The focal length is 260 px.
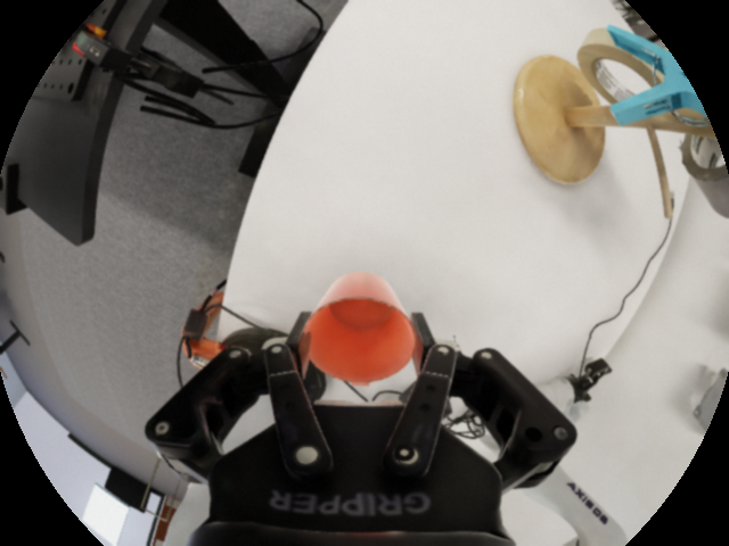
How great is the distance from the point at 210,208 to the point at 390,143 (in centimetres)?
97.1

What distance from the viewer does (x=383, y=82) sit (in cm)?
19.9

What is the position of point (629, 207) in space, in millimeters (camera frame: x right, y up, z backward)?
(437, 108, -259)

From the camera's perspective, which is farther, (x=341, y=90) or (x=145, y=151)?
(x=145, y=151)

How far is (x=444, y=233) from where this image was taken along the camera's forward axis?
0.265 m

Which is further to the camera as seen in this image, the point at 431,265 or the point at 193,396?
the point at 431,265

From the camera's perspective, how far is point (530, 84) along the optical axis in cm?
18.4

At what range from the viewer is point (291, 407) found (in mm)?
68

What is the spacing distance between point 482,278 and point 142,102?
1.418 metres

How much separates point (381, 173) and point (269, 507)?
25.0 cm

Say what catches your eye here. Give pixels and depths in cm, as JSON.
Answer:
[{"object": "red cup", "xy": [367, 329], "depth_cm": 17.3}]

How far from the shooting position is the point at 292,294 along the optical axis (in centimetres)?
28.2

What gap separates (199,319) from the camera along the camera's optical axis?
0.903 ft

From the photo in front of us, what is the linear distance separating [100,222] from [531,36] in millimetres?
1759

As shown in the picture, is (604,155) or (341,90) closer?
(341,90)

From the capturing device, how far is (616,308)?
1.132ft

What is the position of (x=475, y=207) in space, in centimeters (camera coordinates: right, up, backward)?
(11.8, 7.0, -25.4)

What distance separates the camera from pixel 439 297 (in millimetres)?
296
